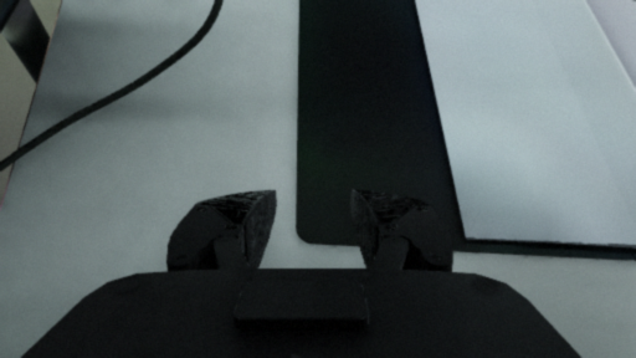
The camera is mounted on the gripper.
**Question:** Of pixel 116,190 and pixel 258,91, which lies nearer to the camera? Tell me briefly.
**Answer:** Between pixel 116,190 and pixel 258,91, the one more in the foreground is pixel 116,190.

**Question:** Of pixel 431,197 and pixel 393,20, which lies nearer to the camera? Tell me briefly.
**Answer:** Between pixel 431,197 and pixel 393,20, the one more in the foreground is pixel 431,197.

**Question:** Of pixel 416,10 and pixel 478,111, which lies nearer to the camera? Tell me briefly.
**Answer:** Between pixel 416,10 and pixel 478,111, the one more in the foreground is pixel 478,111.

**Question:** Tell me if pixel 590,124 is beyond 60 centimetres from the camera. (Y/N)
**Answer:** N.

